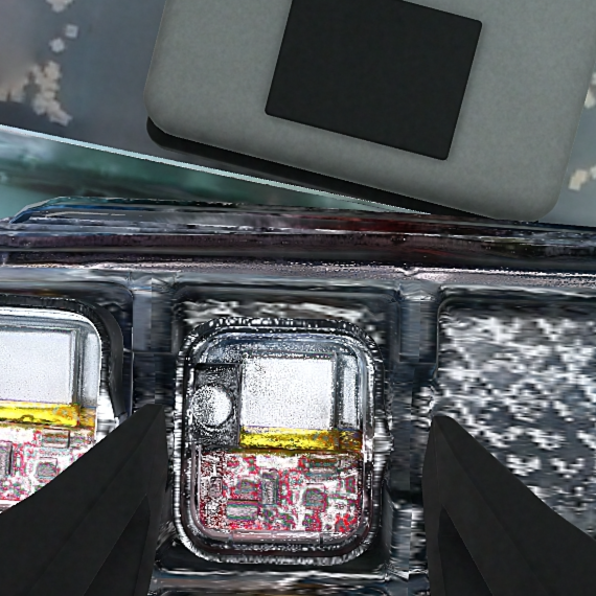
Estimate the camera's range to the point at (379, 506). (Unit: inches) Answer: 5.0 inches
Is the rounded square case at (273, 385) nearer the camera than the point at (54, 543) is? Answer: no
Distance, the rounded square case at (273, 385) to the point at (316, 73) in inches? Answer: 26.2 inches
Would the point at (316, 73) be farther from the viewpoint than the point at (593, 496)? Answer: yes
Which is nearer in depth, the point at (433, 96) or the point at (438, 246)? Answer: the point at (438, 246)
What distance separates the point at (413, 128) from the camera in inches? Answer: 29.6 inches
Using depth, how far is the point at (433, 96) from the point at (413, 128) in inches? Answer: 1.5 inches
